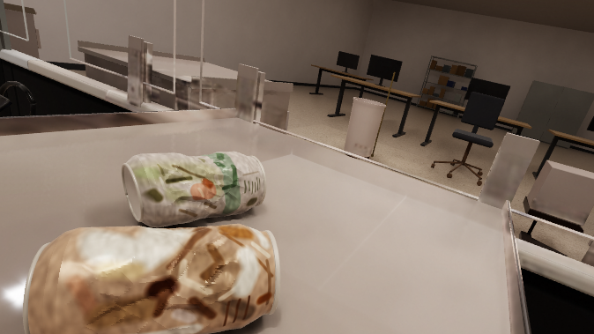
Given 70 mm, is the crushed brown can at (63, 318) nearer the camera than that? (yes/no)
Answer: No.
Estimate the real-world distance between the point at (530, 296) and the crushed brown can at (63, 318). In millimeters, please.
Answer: ~641 mm.
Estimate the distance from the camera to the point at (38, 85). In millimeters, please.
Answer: ~1267 mm.
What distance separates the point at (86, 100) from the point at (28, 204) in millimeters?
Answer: ~948 mm.
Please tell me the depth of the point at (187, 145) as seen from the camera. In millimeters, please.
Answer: ~512 mm.
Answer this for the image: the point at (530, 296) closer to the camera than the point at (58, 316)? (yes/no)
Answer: No.
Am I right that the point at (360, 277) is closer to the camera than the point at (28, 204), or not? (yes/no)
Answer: Yes.
